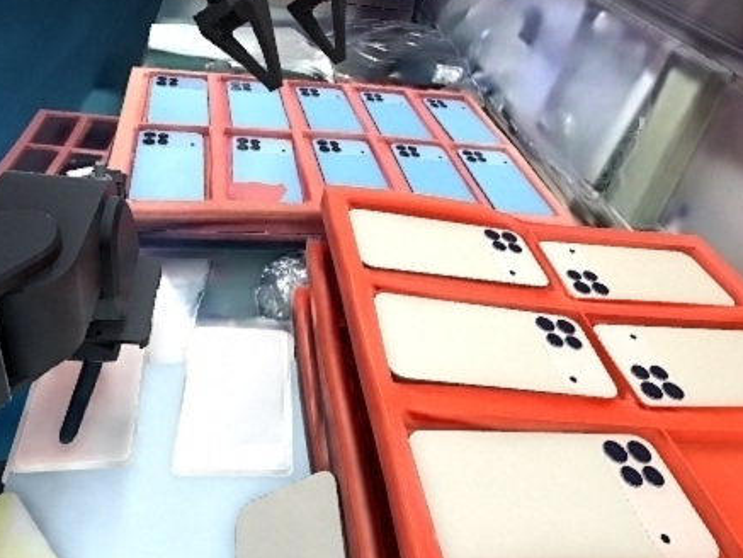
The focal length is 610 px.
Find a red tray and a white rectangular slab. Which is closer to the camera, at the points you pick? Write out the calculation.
Red tray: pixel (226, 208), depth ≈ 64.7 cm
White rectangular slab: pixel (238, 361), depth ≈ 52.6 cm
Comparison: 52.6 < 64.7
Closer: white rectangular slab
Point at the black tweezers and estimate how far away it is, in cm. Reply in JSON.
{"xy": [65, 431], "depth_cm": 43.4}
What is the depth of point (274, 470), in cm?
45.3
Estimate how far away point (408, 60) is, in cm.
114.1
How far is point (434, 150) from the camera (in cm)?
86.6
